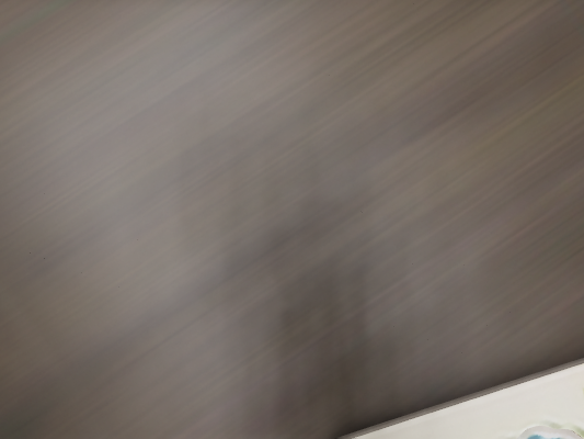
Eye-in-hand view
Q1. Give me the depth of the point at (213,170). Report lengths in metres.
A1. ~0.209 m

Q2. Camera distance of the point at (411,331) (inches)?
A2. ~8.3 in

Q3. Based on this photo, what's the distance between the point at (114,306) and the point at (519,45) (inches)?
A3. ~4.9 in

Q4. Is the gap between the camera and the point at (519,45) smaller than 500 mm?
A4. yes

